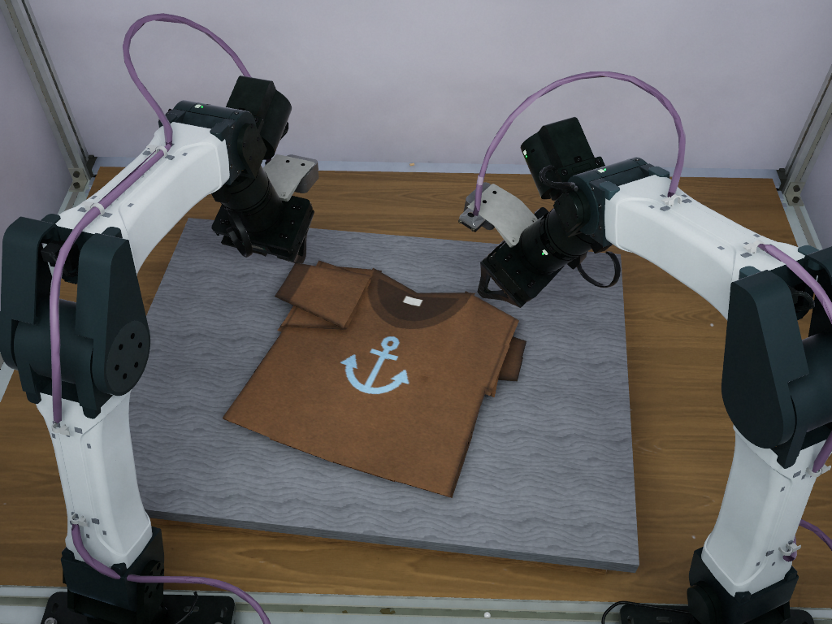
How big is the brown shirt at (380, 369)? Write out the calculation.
Actual size: about 26.3 cm
Edge pixels: (281, 332), (480, 406)
Size in the image = sqrt((480 - 281)^2 + (406 - 332)^2) = 212 px
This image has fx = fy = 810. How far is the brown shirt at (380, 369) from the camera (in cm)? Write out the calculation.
Distance = focal length * actual size / size in the image = 810 * 26.3 / 212 = 100.5 cm
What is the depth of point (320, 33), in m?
1.192
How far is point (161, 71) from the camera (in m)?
1.249
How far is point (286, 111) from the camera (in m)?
0.873
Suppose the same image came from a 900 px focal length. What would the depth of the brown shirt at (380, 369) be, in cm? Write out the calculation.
Distance = focal length * actual size / size in the image = 900 * 26.3 / 212 = 111.7 cm
